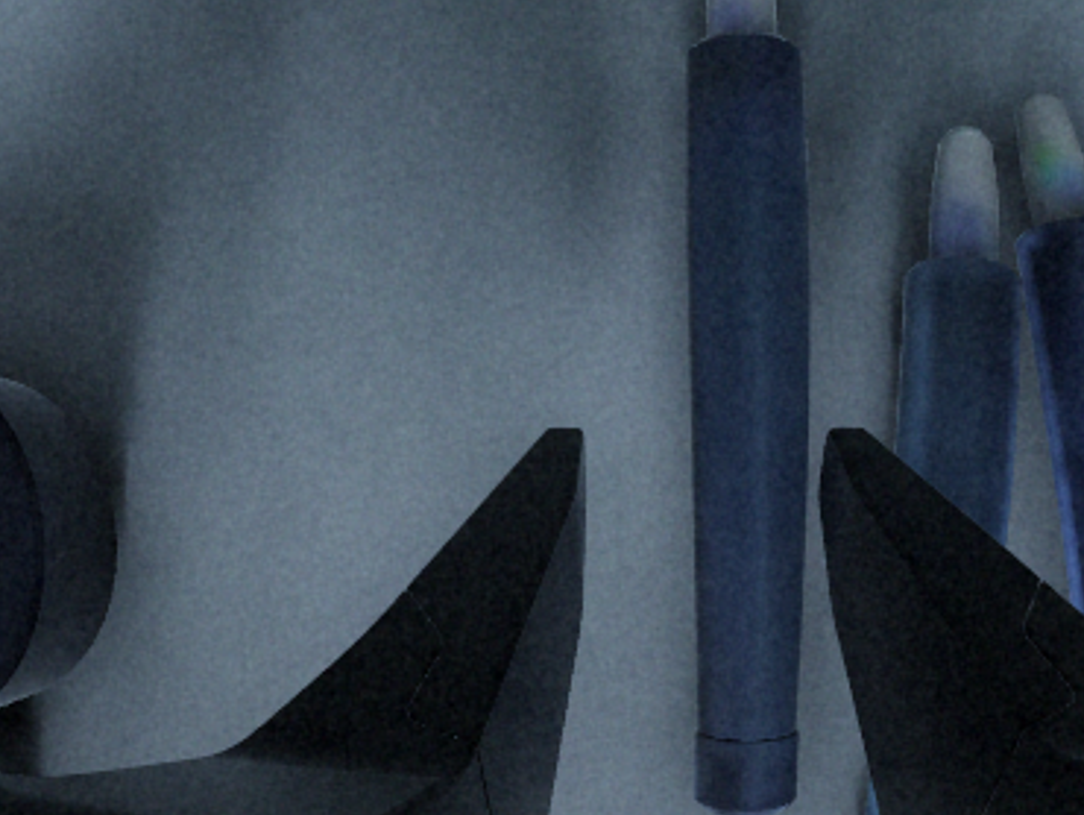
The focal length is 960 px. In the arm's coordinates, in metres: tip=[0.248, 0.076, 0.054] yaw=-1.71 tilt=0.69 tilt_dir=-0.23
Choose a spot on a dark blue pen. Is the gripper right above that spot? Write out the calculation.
Dark blue pen: at (748, 464)
Going straight down, the gripper lands at: (680, 471)
Error right in the picture ≈ 0.006 m
Error up in the picture ≈ 0.000 m
Picture right, in the arm's axes = (cos(yaw), sin(yaw)) = (cos(-1.71), sin(-1.71)) = (-0.139, -0.990)
Picture up, in the arm's axes = (-sin(yaw), cos(yaw)) = (0.990, -0.139)
Move = error right * picture right + error up * picture up = 0.006 * (-0.139, -0.990) + 0.000 * (0.990, -0.139) = (-0.001, -0.006) m
New position = tip + move = (0.248, 0.076) + (-0.001, -0.006) = (0.247, 0.070) m
Length of the move = sqrt((-0.001)^2 + (-0.006)^2) = 0.006 m
Lined up (within 0.02 m)? 0.006 < 0.02, so yes
